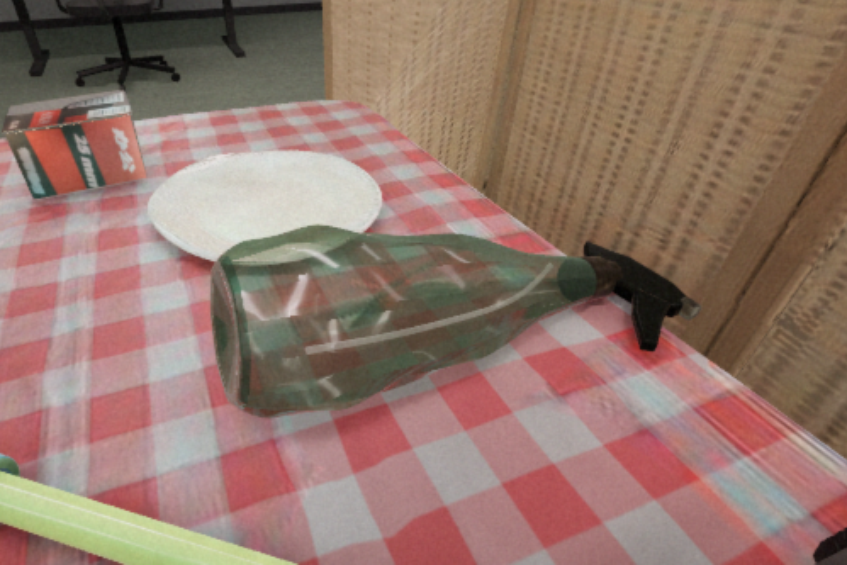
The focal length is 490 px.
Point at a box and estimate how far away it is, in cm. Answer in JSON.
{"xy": [87, 162], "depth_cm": 45.7}
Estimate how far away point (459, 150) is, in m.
1.006
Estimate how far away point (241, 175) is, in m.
0.491
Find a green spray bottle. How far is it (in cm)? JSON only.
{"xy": [362, 307], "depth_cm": 21.7}
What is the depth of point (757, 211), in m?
0.448
